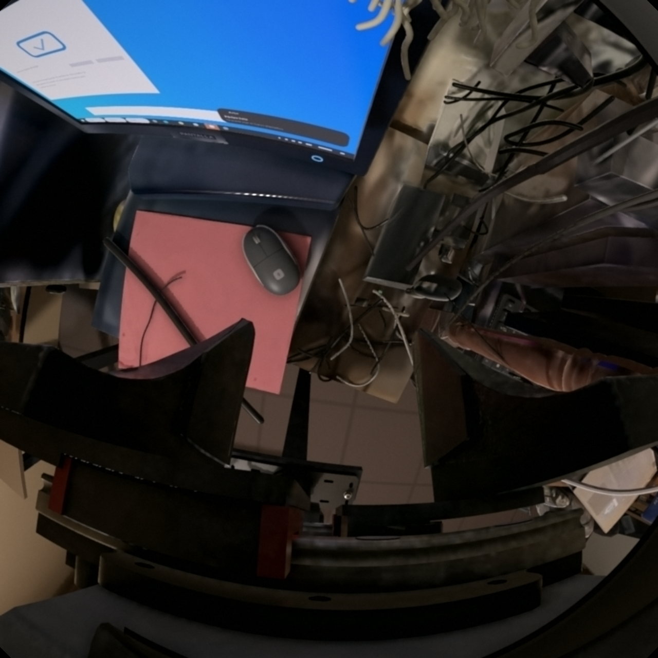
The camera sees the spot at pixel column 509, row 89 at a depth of 13.4 inches.
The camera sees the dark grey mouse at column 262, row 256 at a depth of 14.5 inches.
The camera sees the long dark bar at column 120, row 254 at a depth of 14.8 inches.
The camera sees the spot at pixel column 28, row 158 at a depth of 9.3 inches.
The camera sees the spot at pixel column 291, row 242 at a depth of 15.7 inches.
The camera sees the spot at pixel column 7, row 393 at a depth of 1.2 inches.
